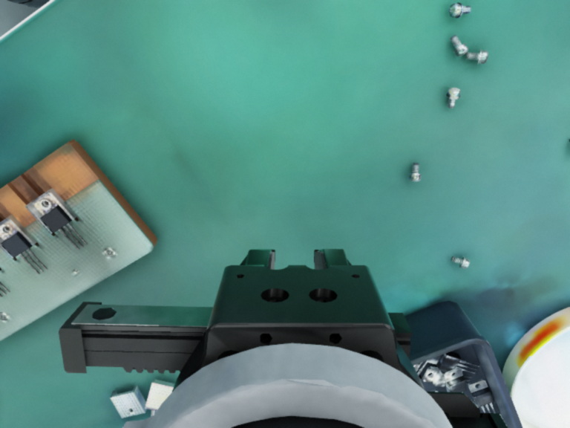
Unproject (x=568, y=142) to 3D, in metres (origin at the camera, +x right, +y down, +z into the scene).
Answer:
(0.129, -0.033, 0.205)

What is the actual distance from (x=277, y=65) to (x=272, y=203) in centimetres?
6.3

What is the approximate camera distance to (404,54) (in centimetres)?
18.9

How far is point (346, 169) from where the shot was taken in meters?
0.209

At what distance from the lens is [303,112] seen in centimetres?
19.9

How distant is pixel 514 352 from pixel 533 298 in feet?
0.109

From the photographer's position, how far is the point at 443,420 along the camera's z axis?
76 mm

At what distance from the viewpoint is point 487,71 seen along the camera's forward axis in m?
0.192

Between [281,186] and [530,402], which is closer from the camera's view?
[281,186]

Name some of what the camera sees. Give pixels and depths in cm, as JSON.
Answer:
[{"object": "white heat sink", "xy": [135, 404], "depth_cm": 26.0}, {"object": "transistor", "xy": [12, 244], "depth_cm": 21.1}]

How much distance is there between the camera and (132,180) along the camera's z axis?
0.211m

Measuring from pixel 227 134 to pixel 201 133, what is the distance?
0.012 m

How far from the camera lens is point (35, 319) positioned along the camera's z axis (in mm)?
232

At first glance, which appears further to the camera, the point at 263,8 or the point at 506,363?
the point at 506,363

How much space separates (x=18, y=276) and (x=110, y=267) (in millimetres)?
46

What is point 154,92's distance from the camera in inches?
7.66

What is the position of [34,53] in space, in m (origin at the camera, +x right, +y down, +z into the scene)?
(-0.105, -0.067, 0.188)

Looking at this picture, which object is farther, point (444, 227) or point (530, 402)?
point (530, 402)
